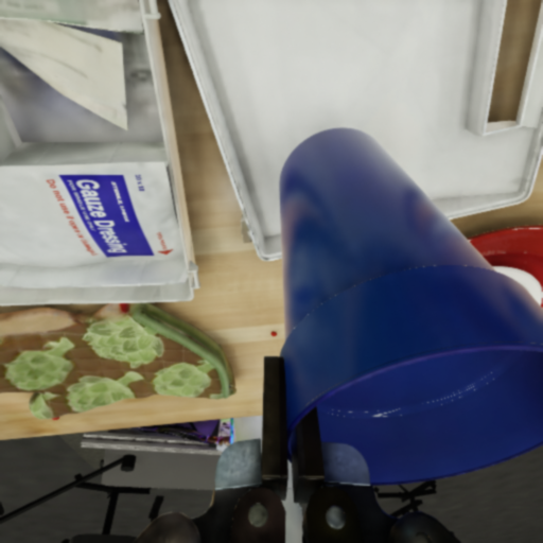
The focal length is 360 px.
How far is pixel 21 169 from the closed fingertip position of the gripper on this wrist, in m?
0.17

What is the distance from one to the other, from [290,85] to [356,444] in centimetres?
20.5

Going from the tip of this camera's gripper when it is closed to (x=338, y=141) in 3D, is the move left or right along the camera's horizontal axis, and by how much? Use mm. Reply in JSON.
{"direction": "right", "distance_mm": 27}

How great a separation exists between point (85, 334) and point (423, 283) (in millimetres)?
331

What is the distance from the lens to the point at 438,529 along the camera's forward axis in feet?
0.26

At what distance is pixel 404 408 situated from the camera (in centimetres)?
15.3

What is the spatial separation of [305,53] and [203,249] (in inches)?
6.62

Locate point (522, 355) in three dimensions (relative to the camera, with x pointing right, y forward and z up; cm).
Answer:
(8.7, 12.7, -2.9)

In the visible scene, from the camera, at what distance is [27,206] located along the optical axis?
0.21 m

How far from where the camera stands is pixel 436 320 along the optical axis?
8.4 cm

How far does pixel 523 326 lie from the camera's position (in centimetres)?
8.4

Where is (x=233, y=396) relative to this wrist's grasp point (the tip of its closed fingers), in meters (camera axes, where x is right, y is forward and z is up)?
(-0.056, 0.360, -0.132)

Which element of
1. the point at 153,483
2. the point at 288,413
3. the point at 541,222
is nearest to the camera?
the point at 288,413

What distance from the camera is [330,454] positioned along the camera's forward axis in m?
0.10

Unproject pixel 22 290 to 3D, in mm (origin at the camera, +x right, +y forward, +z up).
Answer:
(-203, 297, -15)

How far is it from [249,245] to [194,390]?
19.7cm

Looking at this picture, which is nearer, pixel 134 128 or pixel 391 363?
pixel 391 363

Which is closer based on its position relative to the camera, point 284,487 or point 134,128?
point 284,487

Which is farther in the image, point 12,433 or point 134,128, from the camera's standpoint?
point 12,433

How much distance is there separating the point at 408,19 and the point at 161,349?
1.083 feet

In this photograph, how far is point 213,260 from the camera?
1.061 feet

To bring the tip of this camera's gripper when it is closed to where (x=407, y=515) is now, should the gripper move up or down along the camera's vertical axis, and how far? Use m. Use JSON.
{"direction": "down", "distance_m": 0.021}

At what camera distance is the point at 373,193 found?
0.14m

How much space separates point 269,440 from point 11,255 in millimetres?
247

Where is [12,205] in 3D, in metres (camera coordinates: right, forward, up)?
(-0.150, 0.211, 0.038)

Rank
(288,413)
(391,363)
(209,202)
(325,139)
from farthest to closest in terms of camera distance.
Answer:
(209,202) > (325,139) > (288,413) > (391,363)

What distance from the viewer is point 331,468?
0.09m
